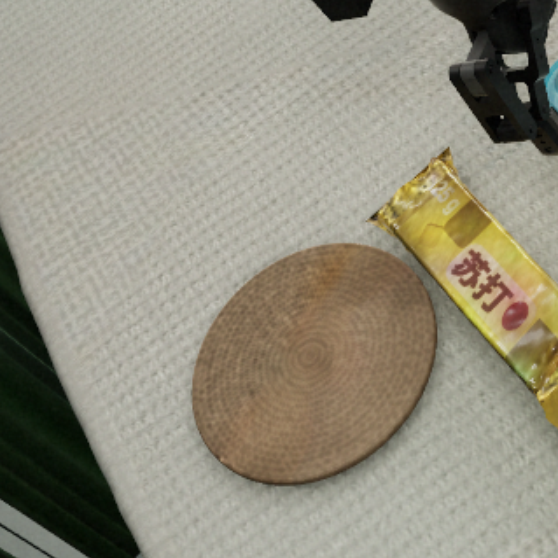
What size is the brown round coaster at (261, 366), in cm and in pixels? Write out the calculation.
Real span ≈ 16.4 cm
Edge pixels: (218, 460), (410, 267)
Span in the image = √((410 - 218)² + (460 - 267)²) = 272 px
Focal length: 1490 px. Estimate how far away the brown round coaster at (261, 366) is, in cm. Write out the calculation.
Distance from the camera = focal length × real span / span in the image = 1490 × 16.4 / 272 = 89.8 cm
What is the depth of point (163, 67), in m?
1.126
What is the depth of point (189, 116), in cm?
108.5
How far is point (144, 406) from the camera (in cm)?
94.6
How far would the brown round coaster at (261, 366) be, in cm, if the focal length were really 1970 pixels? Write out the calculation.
Distance from the camera = focal length × real span / span in the image = 1970 × 16.4 / 272 = 118.8 cm
